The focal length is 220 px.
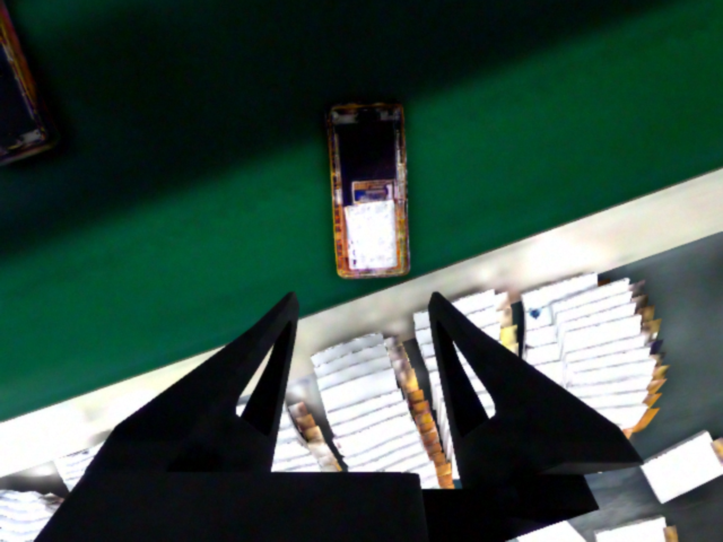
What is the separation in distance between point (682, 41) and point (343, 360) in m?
0.331

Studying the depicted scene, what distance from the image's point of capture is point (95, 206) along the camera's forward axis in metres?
0.168

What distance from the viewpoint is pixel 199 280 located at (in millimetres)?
173

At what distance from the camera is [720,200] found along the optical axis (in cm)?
15.9

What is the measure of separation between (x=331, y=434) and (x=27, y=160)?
0.315 m

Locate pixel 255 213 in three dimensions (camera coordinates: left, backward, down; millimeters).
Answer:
(81, -168, -44)

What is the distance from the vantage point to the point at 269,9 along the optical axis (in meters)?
0.153

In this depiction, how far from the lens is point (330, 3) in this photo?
153mm

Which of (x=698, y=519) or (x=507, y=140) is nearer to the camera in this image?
(x=507, y=140)

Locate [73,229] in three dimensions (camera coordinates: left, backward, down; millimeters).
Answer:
(224, -170, -32)

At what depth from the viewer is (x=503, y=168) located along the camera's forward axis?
163 millimetres

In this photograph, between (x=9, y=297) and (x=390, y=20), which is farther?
(x=9, y=297)

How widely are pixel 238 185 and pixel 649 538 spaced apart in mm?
446

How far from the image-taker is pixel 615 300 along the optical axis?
153 mm

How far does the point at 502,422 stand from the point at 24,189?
334 mm

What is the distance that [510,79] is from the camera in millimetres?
157

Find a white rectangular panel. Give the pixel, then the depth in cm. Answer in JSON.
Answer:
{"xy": [702, 460], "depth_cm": 17.7}

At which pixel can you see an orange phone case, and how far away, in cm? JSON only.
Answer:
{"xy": [350, 134], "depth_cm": 15.4}
